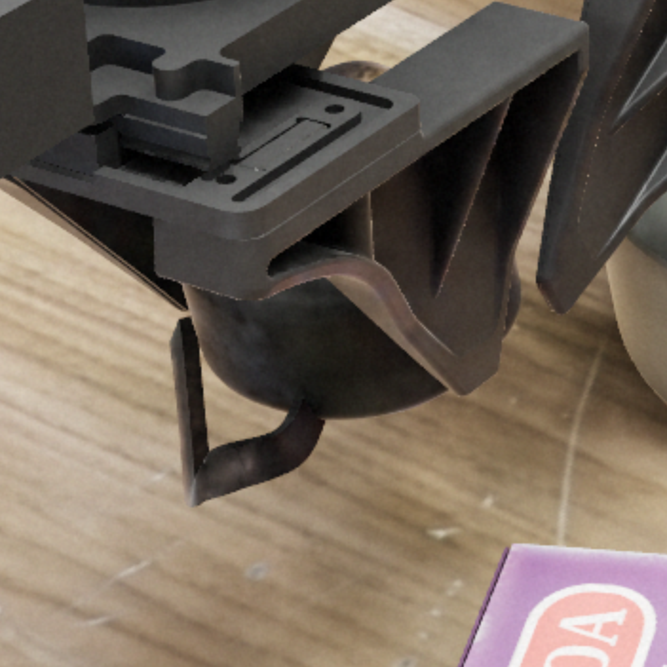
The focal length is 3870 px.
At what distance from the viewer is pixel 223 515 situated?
2.721 ft

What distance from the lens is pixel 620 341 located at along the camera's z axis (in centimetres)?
84.6

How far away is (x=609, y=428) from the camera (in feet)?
2.709

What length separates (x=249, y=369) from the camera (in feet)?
2.409

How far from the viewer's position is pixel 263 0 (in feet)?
2.117

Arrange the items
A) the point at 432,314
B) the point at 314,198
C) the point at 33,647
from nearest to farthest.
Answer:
the point at 314,198 → the point at 432,314 → the point at 33,647

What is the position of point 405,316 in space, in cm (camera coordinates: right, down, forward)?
(1.3, -0.3, 69.0)

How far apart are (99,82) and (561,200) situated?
0.122 m

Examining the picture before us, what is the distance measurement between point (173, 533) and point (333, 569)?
0.039 metres

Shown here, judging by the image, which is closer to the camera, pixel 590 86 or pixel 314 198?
pixel 314 198

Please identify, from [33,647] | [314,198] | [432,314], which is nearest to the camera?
[314,198]

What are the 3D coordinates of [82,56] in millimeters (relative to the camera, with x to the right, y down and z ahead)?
(-38, -42, 587)

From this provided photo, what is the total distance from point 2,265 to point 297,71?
0.259 metres

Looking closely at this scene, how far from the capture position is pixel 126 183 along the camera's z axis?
2.057 ft

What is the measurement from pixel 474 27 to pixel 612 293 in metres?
0.158

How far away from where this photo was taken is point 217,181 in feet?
2.057

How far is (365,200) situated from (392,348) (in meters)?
0.074

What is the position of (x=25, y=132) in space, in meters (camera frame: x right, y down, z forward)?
(-0.046, -0.030, 0.580)

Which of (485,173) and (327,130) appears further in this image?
(485,173)

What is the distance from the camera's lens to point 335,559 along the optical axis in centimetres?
81.3

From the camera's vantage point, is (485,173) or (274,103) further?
(485,173)

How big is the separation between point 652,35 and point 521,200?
0.045m

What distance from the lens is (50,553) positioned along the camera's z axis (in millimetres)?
831
